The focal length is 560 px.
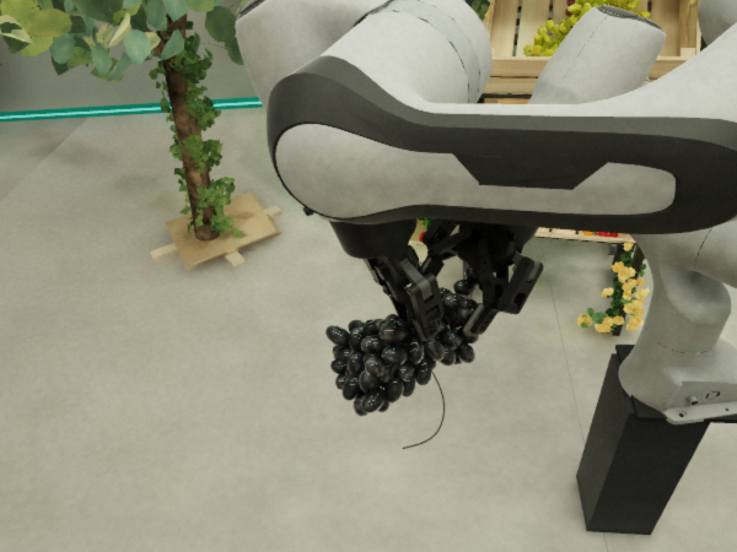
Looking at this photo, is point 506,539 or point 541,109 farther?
point 506,539

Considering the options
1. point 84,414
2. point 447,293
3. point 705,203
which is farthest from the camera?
point 84,414

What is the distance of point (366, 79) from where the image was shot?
29.4cm

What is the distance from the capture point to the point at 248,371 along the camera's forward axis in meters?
1.774

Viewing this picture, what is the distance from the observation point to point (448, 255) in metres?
0.642

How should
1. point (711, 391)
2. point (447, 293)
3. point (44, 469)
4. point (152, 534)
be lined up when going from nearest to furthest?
point (447, 293) < point (711, 391) < point (152, 534) < point (44, 469)

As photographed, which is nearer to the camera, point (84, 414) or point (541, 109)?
point (541, 109)

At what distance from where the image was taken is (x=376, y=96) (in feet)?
0.943

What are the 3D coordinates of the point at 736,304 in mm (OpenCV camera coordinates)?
(1175, 92, 1789)

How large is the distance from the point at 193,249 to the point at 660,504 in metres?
1.803

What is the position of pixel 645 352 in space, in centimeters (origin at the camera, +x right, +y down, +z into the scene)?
(47.7, 13.2, 96.1)

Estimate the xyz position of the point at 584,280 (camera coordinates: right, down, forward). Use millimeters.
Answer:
(750, 15, 1942)

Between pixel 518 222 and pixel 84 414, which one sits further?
pixel 84 414

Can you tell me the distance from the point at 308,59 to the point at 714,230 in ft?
2.143

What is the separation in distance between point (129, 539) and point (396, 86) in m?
1.470

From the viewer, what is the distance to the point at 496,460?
1.458 meters

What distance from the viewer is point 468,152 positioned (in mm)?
275

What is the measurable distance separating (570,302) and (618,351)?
2.638ft

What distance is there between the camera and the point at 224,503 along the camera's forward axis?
143.8cm

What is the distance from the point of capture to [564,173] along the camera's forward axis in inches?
10.40

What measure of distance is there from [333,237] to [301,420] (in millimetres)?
882

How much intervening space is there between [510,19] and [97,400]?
1627 millimetres

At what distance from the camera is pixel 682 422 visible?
0.961 meters
